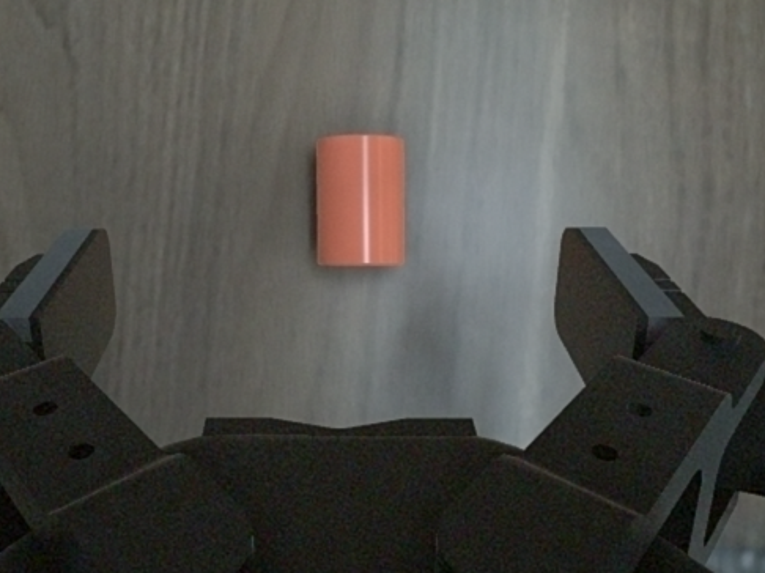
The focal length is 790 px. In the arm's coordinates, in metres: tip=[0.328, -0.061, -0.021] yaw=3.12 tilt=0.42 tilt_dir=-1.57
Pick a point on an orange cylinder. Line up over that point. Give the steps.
Orange cylinder: at (365, 161)
Where the gripper would land: (333, 257)
Error right in the image ≈ 0.008 m
Error up in the image ≈ 0.026 m
Image right, in the arm's axes = (cos(yaw), sin(yaw)) = (cos(3.12), sin(3.12)) = (-1.000, 0.022)
Image up, in the arm's axes = (-sin(yaw), cos(yaw)) = (-0.022, -1.000)
Move = error right × image right + error up × image up = 0.008 × (-1.000, 0.022) + 0.026 × (-0.022, -1.000) = (-0.009, -0.026) m
Goal = tip + move = (0.328, -0.061) + (-0.009, -0.026) = (0.319, -0.087) m
Distance to move = √((-0.009)² + (-0.026)²) = 0.028 m
Lined up already (within 0.02 m)? 0.028 ≥ 0.02, so no
